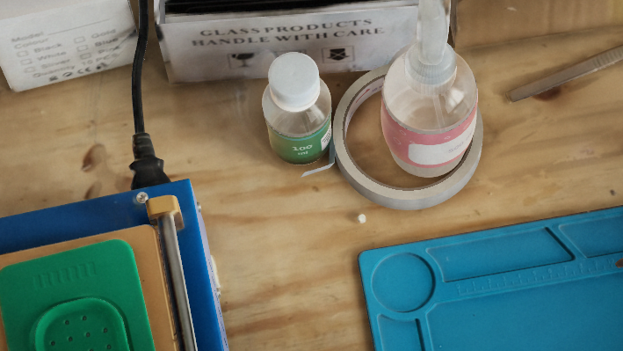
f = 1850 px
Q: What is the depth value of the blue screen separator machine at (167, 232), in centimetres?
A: 110.4 centimetres.
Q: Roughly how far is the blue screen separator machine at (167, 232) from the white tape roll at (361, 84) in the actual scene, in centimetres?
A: 20.6 centimetres.
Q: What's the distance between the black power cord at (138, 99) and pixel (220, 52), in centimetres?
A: 6.6 centimetres.
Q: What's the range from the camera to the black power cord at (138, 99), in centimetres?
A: 120.2 centimetres.
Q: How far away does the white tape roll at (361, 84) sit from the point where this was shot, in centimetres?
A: 124.2 centimetres.
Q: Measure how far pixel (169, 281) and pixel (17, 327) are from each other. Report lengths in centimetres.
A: 9.3 centimetres.
